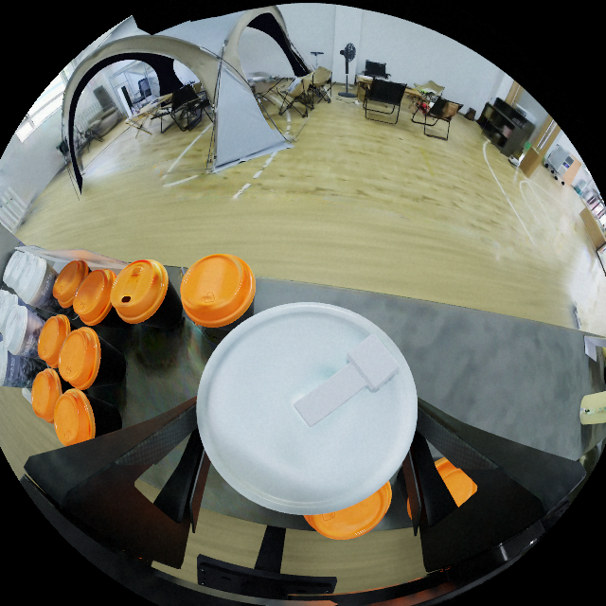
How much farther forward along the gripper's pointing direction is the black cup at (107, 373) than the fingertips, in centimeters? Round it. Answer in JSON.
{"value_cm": 11}
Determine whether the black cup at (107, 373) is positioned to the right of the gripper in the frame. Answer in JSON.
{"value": false}
